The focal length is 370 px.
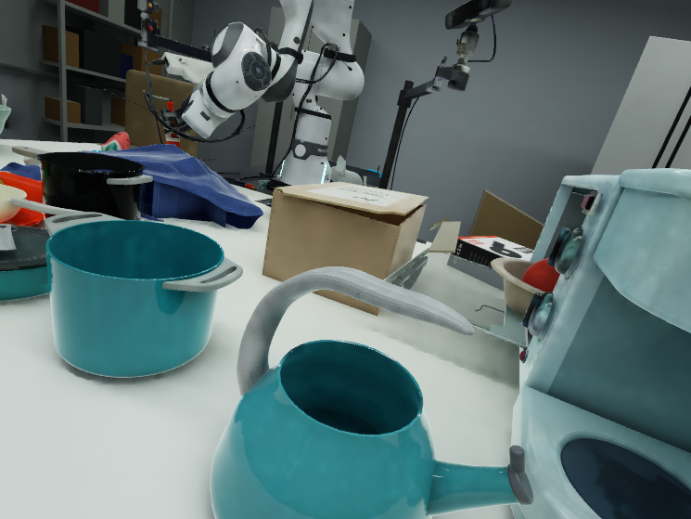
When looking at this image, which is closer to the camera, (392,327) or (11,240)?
(11,240)

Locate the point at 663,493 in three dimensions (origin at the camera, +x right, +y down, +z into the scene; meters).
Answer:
(0.178, 0.131, 0.206)

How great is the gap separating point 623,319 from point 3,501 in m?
0.360

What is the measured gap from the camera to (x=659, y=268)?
157 millimetres

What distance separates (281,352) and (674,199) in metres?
0.280

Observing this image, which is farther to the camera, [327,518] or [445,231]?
[445,231]

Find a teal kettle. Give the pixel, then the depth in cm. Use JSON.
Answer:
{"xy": [285, 429], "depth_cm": 16.1}

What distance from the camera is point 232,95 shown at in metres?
0.738

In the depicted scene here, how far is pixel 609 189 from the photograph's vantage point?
24.8 centimetres

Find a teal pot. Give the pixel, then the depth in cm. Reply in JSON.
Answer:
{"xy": [142, 274], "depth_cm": 33.0}

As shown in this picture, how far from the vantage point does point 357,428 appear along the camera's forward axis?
10.15 inches

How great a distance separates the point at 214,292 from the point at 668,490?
309 mm

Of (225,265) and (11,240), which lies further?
(11,240)

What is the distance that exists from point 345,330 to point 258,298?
105 millimetres

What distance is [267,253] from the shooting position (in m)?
0.460

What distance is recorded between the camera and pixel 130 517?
17.5cm

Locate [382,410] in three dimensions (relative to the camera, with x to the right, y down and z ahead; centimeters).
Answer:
(2.5, 10.3, 25.1)

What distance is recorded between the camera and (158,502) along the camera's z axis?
18.4cm

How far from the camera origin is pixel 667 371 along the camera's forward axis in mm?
244
